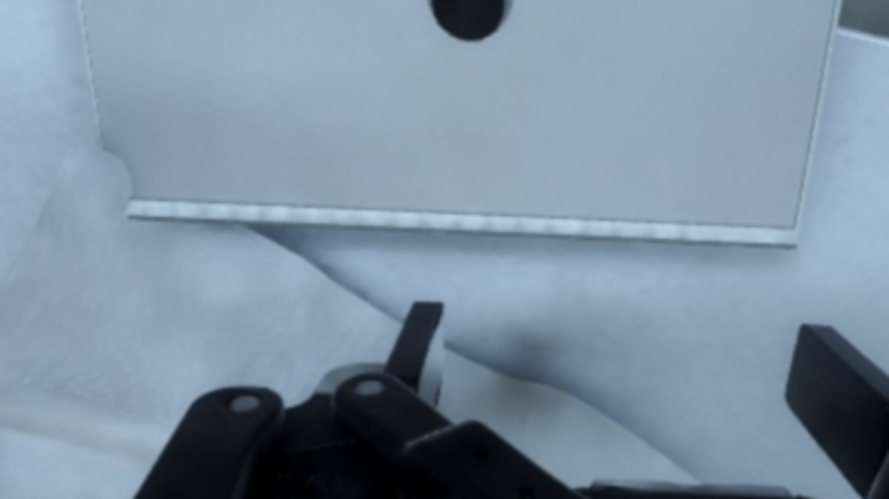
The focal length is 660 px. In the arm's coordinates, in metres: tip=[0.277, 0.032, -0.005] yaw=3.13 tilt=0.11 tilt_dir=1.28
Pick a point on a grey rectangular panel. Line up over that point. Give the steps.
Grey rectangular panel: at (456, 33)
Where the gripper would land: (596, 258)
Error right in the image ≈ -0.044 m
Error up in the image ≈ 0.065 m
Image right, in the arm's axes = (cos(yaw), sin(yaw)) = (cos(3.13), sin(3.13)) = (-1.000, 0.012)
Image up, in the arm's axes = (-sin(yaw), cos(yaw)) = (-0.012, -1.000)
Move = error right × image right + error up × image up = -0.044 × (-1.000, 0.012) + 0.065 × (-0.012, -1.000) = (0.043, -0.066) m
Target = tip + move = (0.277, 0.032) + (0.043, -0.066) = (0.320, -0.034) m
Distance to move = √(0.043² + (-0.066)²) = 0.079 m
Lined up before moving (within 0.02 m)? 0.079 ≥ 0.02, so no
